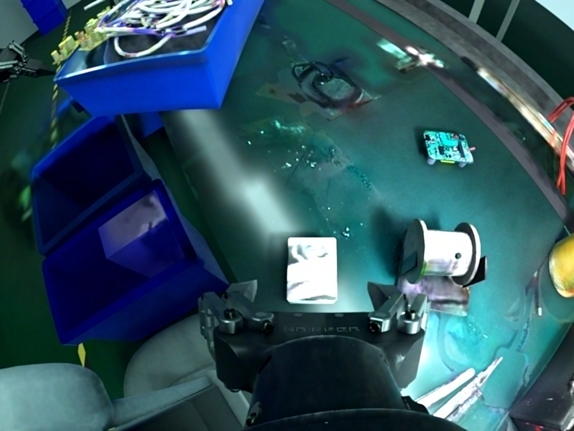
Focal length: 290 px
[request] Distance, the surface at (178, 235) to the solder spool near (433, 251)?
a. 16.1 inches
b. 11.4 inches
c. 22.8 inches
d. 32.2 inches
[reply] c
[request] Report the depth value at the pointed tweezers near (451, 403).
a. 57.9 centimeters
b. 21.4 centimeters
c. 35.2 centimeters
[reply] b
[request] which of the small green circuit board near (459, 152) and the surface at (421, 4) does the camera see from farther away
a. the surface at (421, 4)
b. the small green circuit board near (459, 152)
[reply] a
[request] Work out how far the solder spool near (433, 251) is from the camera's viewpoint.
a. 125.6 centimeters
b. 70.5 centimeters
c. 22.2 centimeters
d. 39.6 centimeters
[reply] c
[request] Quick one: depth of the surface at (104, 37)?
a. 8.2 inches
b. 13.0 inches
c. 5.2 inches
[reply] b
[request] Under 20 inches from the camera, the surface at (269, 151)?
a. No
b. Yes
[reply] b
